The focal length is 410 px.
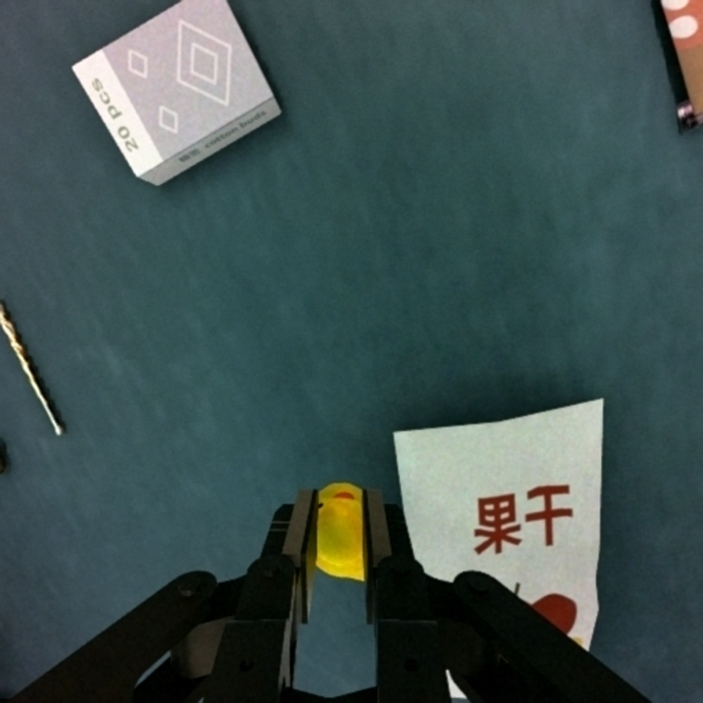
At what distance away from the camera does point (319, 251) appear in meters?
0.219

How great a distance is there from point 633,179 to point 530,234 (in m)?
0.057

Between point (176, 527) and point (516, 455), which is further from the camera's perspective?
point (176, 527)

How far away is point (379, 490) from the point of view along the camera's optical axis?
0.143 m

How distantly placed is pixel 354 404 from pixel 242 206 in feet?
0.402

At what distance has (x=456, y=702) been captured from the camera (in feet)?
0.901

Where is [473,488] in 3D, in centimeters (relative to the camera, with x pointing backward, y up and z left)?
(-21.1, -7.0, -6.2)

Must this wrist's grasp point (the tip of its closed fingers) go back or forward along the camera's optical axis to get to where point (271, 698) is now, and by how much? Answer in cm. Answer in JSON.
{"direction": "back", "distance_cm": 7.5}

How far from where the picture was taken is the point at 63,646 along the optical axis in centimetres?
26.8

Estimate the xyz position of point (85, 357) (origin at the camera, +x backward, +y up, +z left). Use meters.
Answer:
(-0.231, -0.003, 0.148)

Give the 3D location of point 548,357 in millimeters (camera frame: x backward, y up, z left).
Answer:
(-230, -3, -109)

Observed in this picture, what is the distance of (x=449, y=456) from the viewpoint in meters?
0.212

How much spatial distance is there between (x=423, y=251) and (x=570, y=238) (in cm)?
7.7

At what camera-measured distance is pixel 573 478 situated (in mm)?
212

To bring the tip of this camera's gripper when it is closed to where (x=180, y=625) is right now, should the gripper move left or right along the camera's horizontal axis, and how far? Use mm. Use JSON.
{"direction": "left", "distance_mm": 33}

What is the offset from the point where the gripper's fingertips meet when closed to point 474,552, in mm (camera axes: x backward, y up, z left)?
(-69, -43, -67)

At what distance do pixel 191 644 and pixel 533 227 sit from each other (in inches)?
8.77

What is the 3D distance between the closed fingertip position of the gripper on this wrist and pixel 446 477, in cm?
8.7

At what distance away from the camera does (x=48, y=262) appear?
0.726 ft

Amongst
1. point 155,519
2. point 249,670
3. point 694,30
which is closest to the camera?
point 249,670

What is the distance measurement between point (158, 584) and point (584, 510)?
0.829 ft

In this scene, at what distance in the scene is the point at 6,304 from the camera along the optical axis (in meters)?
0.226

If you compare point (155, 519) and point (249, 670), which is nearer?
point (249, 670)

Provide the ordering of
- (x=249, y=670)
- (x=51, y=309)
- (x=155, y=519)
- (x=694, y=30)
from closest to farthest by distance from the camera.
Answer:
(x=249, y=670), (x=694, y=30), (x=51, y=309), (x=155, y=519)

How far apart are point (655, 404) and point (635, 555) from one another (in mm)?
97

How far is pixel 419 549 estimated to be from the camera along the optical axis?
219mm

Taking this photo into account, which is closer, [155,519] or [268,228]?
[268,228]
